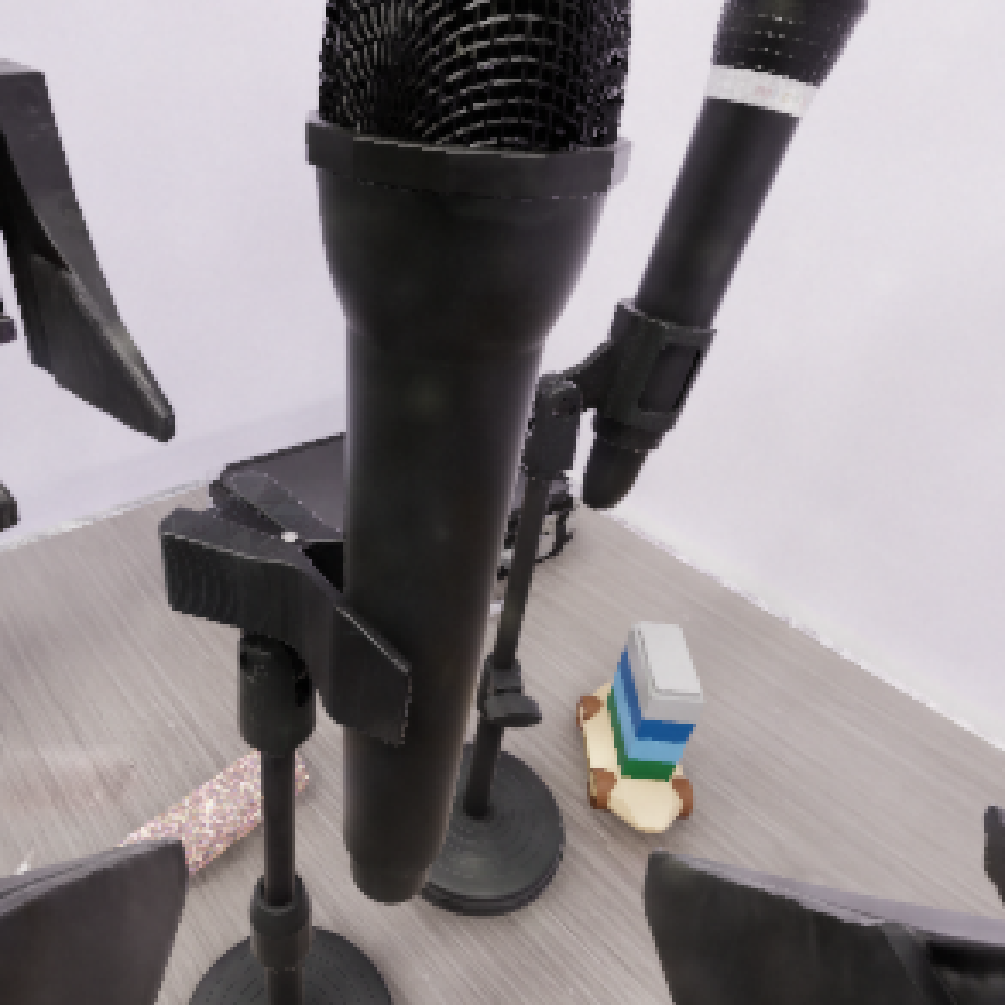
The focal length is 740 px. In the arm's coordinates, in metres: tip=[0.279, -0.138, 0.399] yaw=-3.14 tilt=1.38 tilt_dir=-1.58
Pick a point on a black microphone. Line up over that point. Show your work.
Black microphone: at (444, 121)
Where the gripper would land: below the picture
Gap right in the picture ~ -0.002 m
Gap up in the picture ~ 0.043 m
Picture right, in the arm's axes = (cos(yaw), sin(yaw)) = (cos(-3.14), sin(-3.14)) = (-1.000, -0.002)
Picture up, in the arm's axes = (-sin(yaw), cos(yaw)) = (0.002, -1.000)
Move = gap right * picture right + gap up * picture up = -0.002 * (-1.000, -0.002) + 0.043 * (0.002, -1.000) = (0.002, -0.043) m
Goal = tip + move = (0.279, -0.138) + (0.002, -0.043) = (0.281, -0.181) m
Length of the move = sqrt(0.002**2 + (-0.043)**2) = 0.043 m
Already lined up (within 0.02 m)? 0.043 >= 0.02, so no
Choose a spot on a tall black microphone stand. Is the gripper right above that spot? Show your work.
Tall black microphone stand: at (475, 876)
Where the gripper would land: below the picture
Gap right in the picture ~ 0.061 m
Gap up in the picture ~ 0.167 m
Picture right, in the arm's axes = (cos(yaw), sin(yaw)) = (cos(-3.14), sin(-3.14)) = (-1.000, -0.002)
Picture up, in the arm's axes = (-sin(yaw), cos(yaw)) = (0.002, -1.000)
Move = gap right * picture right + gap up * picture up = 0.061 * (-1.000, -0.002) + 0.167 * (0.002, -1.000) = (-0.061, -0.167) m
Goal = tip + move = (0.279, -0.138) + (-0.061, -0.167) = (0.218, -0.305) m
Length of the move = sqrt((-0.061)**2 + (-0.167)**2) = 0.178 m
Lined up (within 0.02 m)? 0.178 >= 0.02, so no
